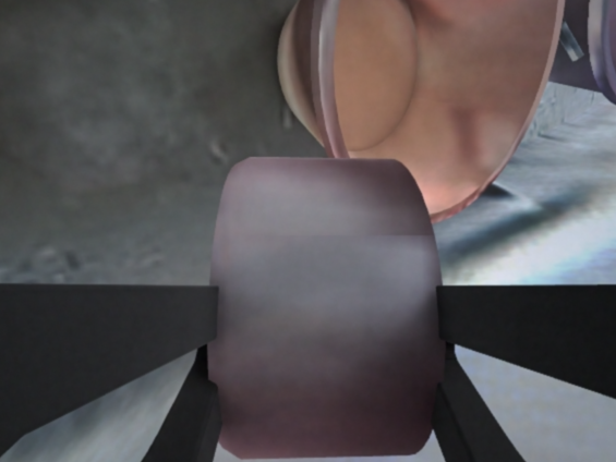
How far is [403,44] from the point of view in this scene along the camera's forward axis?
351 millimetres

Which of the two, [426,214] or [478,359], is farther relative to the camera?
[478,359]

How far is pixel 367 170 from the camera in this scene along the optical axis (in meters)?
0.077

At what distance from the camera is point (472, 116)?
13.32 inches

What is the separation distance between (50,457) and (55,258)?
17.7 cm

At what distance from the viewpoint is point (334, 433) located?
0.208 feet

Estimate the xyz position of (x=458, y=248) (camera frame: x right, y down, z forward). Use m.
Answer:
(0.186, 0.022, 0.391)

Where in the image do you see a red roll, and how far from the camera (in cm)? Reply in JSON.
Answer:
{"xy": [319, 317], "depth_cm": 5.8}

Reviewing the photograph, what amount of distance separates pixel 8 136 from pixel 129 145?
3.40 inches

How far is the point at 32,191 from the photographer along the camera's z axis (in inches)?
10.64

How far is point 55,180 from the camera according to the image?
0.905 feet

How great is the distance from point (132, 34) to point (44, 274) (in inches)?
9.22

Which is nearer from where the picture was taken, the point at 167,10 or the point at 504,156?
the point at 167,10

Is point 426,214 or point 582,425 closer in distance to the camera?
point 426,214

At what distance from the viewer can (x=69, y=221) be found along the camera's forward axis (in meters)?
0.290

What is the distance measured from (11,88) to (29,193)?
84 mm

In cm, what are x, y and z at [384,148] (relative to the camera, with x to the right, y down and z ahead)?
(9.0, -9.7, 37.3)

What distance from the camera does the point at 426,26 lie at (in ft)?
1.122
